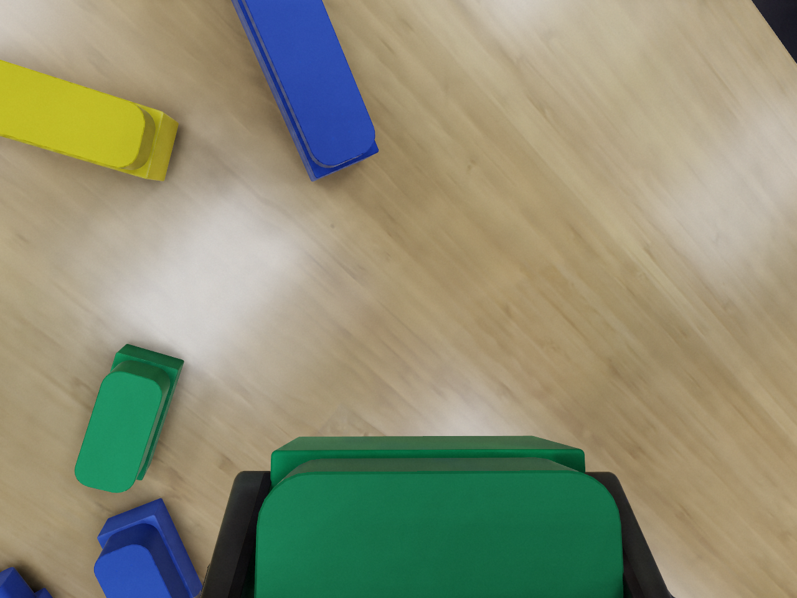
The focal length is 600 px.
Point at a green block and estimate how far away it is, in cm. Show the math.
Location: (137, 420)
Edges: (104, 490), (150, 350)
Size in the image = sqrt((150 - 104)**2 + (490 - 350)**2) = 147 px
Physical size ~ 7.1 cm
Distance from the camera = focal length * physical size / size in the image = 600 * 7.1 / 147 = 29.0 cm
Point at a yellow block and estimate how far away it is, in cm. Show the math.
Location: (28, 113)
Edges: (71, 156), (91, 89)
Size in the image = sqrt((91 - 71)**2 + (156 - 89)**2) = 70 px
Physical size ~ 2.9 cm
Distance from the camera = focal length * physical size / size in the image = 600 * 2.9 / 70 = 24.9 cm
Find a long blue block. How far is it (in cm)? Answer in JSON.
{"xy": [322, 123], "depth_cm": 24.3}
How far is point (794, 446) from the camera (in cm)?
40.7
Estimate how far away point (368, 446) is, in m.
0.127
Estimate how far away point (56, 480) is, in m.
0.324
